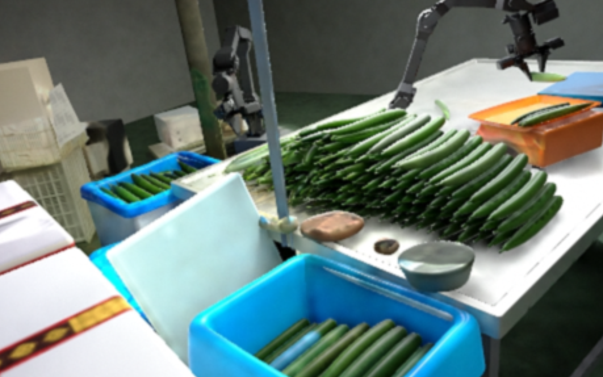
farther of the spot at x=436, y=352 and the spot at x=142, y=263 - The spot at x=142, y=263
farther object (the spot at x=125, y=195 | the spot at x=527, y=241) - The spot at x=125, y=195
range to the spot at x=130, y=187 - 1772mm
